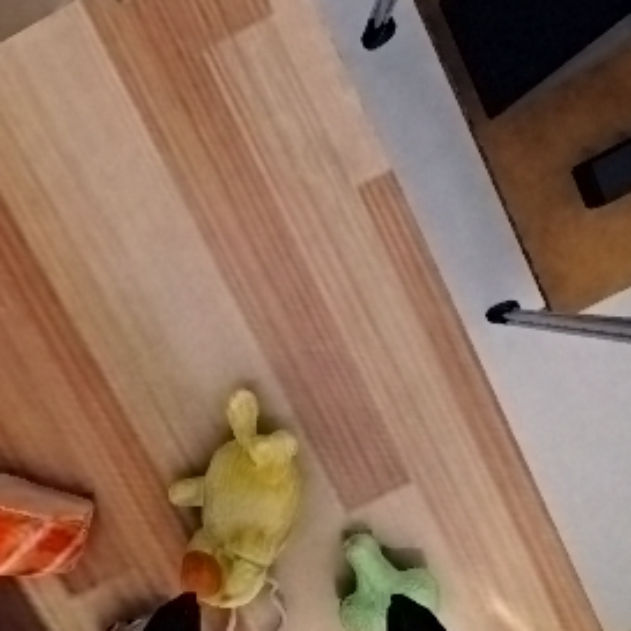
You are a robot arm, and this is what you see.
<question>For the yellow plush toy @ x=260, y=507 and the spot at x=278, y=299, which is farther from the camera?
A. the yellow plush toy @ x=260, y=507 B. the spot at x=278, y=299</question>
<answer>B</answer>
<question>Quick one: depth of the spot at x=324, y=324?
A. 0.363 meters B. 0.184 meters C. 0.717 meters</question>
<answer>B</answer>
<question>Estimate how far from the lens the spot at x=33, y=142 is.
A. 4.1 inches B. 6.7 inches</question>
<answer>B</answer>
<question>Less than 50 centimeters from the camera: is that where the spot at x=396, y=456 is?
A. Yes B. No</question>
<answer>A</answer>
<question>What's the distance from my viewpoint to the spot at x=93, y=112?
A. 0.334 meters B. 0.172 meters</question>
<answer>B</answer>
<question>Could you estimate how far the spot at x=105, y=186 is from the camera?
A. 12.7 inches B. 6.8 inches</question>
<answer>B</answer>
